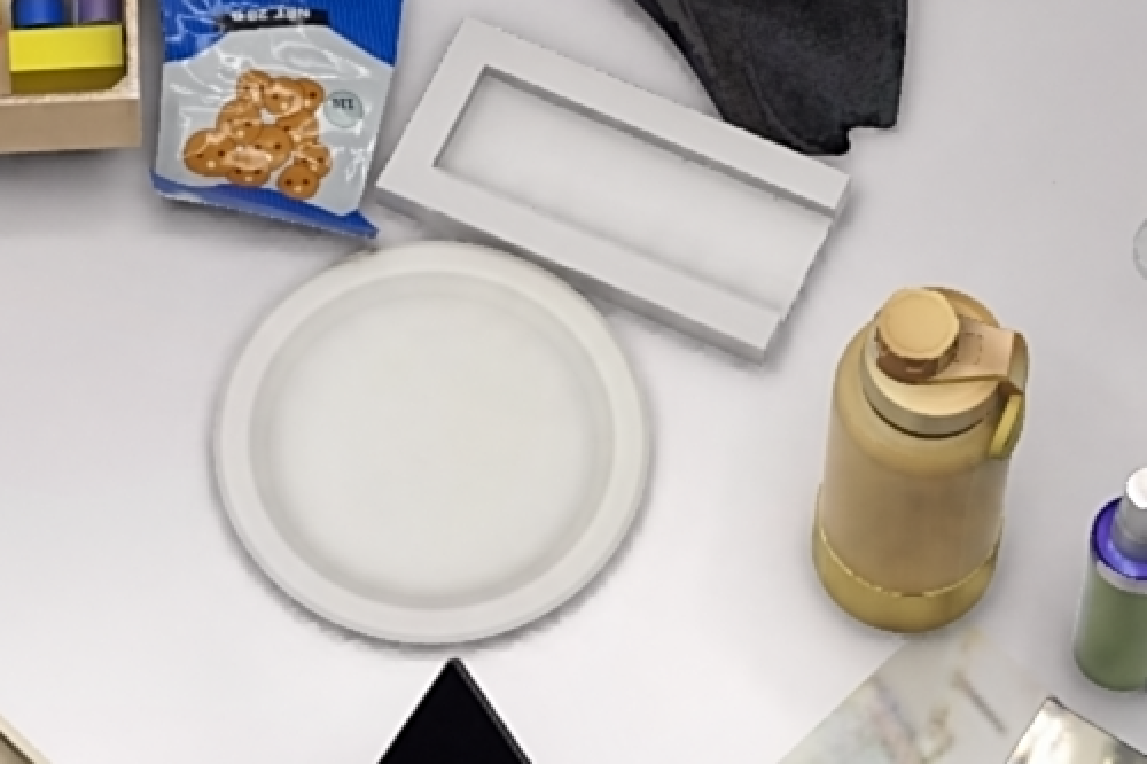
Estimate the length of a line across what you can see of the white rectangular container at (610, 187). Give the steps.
Physical span ≈ 22.2 cm
Opposite edges: (415, 105), (810, 272)
Apparent span = √((810 − 415)² + (272 − 105)²) = 429 px
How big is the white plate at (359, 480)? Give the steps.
Physical span ≈ 22.1 cm
Opposite edges: (213, 441), (649, 441)
Apparent span = 649 − 213 = 436 px
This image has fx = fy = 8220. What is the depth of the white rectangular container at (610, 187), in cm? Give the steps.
Depth = focal length × physical span / apparent span = 8220 × 22.2 / 429 = 425.4 cm
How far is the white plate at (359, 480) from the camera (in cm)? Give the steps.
Depth = focal length × physical span / apparent span = 8220 × 22.1 / 436 = 416.7 cm
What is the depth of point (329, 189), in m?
4.25
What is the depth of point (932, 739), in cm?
410.8
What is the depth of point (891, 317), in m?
3.94
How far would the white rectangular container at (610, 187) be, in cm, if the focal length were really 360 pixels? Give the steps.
Depth = focal length × physical span / apparent span = 360 × 22.2 / 429 = 18.6 cm
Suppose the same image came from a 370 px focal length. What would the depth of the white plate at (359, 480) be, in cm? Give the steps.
Depth = focal length × physical span / apparent span = 370 × 22.1 / 436 = 18.8 cm
